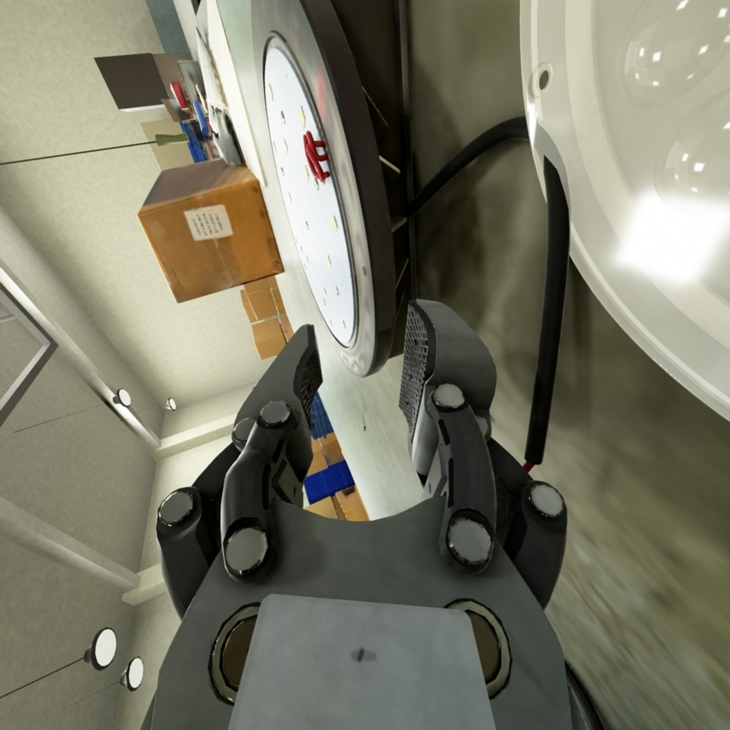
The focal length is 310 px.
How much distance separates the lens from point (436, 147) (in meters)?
0.126

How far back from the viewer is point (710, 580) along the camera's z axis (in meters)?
0.081

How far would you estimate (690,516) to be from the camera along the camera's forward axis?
0.264 ft

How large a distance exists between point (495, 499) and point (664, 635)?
0.328 ft

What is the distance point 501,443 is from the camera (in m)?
0.152

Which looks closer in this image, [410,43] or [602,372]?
[602,372]

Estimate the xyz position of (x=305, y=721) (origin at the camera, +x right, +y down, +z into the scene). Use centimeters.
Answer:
(-0.9, 5.6, 4.8)

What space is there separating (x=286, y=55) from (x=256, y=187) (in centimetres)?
84.7

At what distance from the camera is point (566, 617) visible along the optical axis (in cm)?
14.9

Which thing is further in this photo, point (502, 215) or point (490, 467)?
point (502, 215)

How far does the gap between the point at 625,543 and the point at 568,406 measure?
49mm

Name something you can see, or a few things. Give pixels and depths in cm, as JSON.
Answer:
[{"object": "white sheet", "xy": [221, 53], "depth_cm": 66.4}, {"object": "carton", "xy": [188, 206], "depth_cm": 81.6}]

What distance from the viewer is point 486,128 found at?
0.100 meters

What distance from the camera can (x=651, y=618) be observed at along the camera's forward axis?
10.2cm

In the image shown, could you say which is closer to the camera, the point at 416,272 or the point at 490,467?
the point at 490,467

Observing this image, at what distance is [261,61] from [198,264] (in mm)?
855

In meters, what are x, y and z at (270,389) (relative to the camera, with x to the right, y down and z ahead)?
(-0.031, 0.008, 0.099)

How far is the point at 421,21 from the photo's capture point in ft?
0.365
